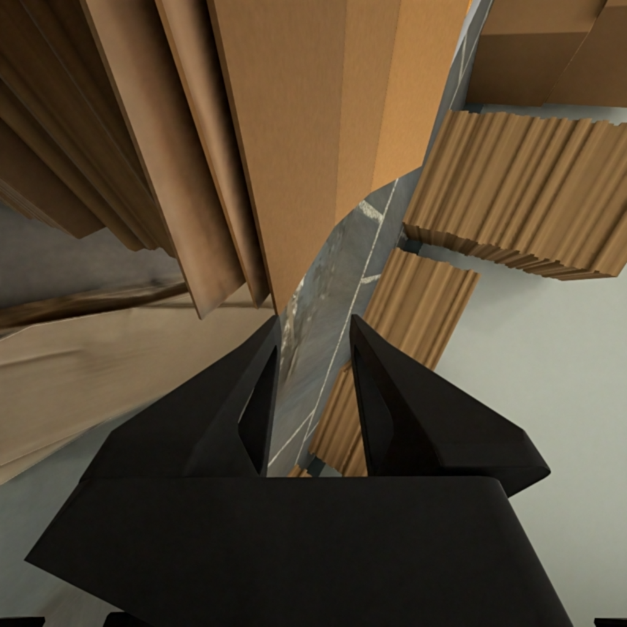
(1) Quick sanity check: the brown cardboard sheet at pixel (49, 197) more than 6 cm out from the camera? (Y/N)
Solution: Y
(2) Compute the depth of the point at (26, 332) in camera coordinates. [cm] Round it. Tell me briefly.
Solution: Looks like 18 cm.
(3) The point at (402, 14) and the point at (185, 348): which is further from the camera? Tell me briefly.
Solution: It's the point at (185, 348).
